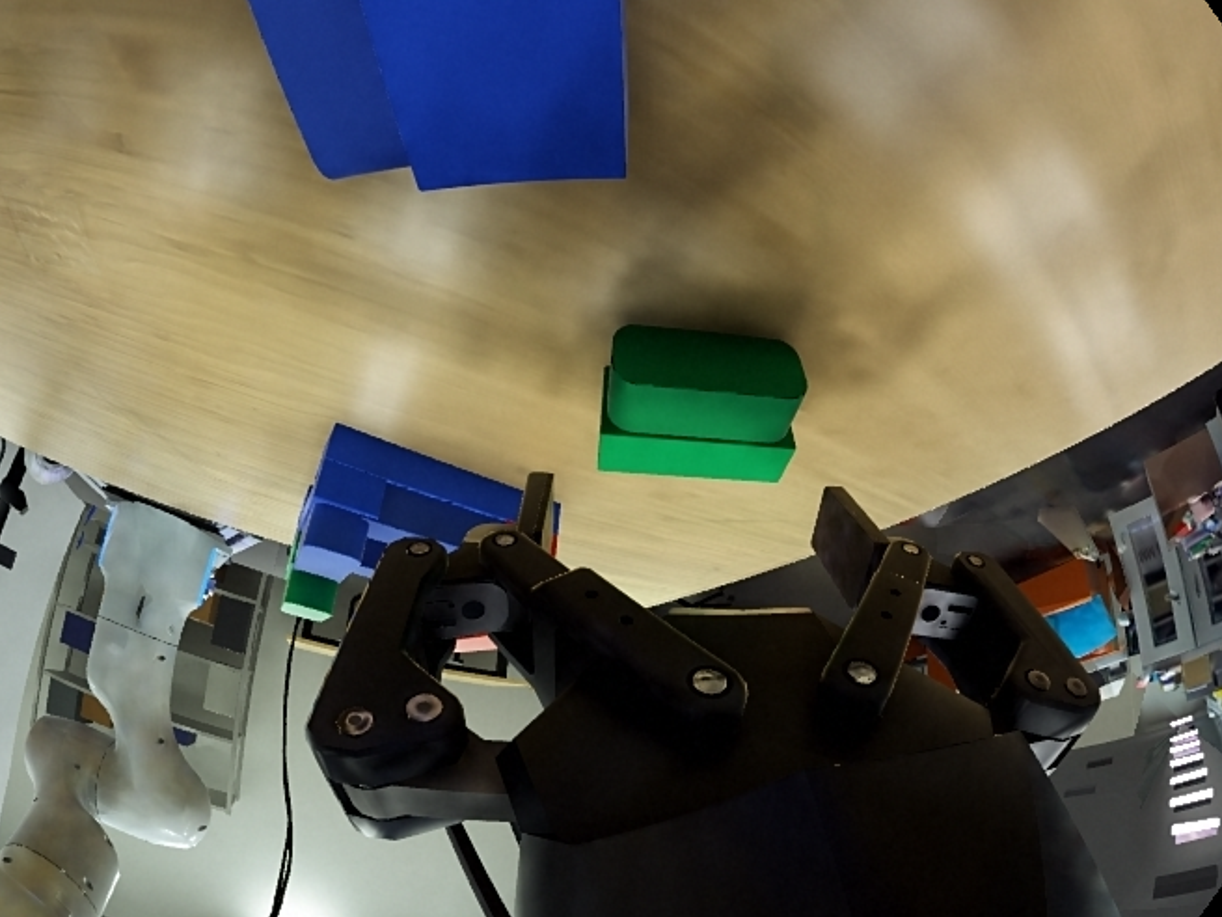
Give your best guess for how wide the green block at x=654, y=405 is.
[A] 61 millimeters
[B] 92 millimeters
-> A
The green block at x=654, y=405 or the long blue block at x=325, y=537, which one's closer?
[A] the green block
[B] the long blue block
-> A
